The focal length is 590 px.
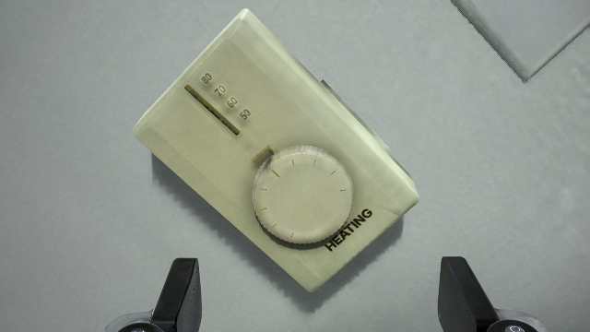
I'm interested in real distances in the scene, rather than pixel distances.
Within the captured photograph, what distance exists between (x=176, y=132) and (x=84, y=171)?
7.7cm

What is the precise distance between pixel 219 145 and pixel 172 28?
6.6 centimetres

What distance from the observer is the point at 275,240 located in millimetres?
270

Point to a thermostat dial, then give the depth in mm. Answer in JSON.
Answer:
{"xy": [312, 205], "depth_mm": 257}

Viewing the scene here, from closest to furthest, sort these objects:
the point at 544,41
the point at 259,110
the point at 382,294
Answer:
the point at 259,110, the point at 544,41, the point at 382,294

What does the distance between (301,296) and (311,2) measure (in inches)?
6.15

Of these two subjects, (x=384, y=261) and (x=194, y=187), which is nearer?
(x=194, y=187)

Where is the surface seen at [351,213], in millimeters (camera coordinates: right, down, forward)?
(25, 21, 265)

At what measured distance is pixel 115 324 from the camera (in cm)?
15.3

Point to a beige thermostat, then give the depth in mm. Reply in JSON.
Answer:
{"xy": [271, 104], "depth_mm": 249}

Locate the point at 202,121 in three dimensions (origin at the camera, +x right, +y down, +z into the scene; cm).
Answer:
(-3.9, -1.9, 25.1)

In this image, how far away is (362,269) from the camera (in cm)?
32.1

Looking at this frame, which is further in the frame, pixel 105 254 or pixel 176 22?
pixel 105 254

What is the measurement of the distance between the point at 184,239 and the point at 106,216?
4.2cm

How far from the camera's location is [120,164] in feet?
0.99

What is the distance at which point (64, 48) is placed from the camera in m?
0.28

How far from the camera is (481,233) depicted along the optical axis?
0.31 m

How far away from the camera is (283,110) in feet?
0.82

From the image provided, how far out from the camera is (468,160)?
0.30 metres
